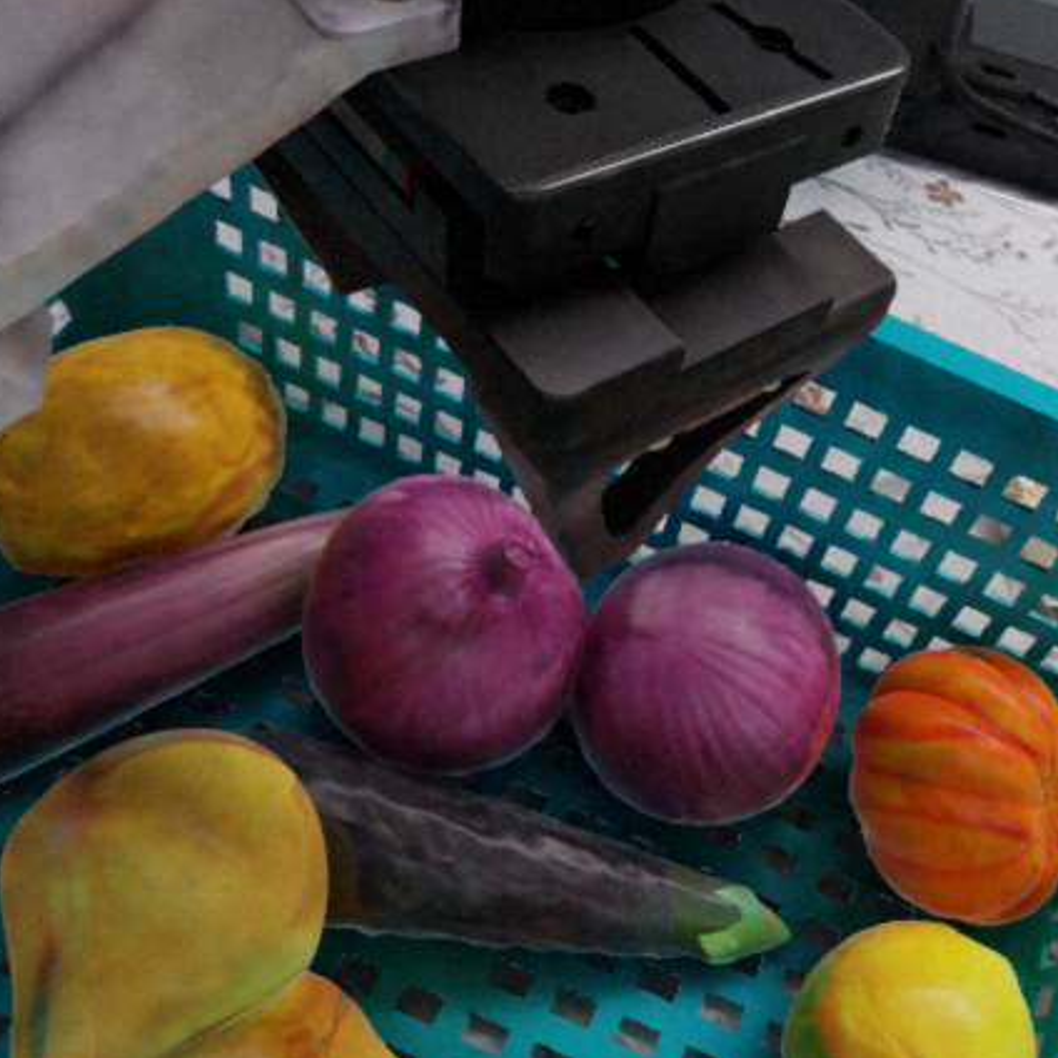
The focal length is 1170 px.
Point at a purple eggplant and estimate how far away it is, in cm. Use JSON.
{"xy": [23, 667], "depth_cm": 25.4}
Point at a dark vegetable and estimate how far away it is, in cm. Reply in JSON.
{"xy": [595, 884], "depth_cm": 26.6}
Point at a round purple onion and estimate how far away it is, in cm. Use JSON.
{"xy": [460, 677], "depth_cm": 25.9}
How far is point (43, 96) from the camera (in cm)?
12.9
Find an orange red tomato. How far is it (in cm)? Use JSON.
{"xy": [954, 817], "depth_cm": 26.5}
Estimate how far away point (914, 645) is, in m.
0.319
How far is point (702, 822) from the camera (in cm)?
28.1
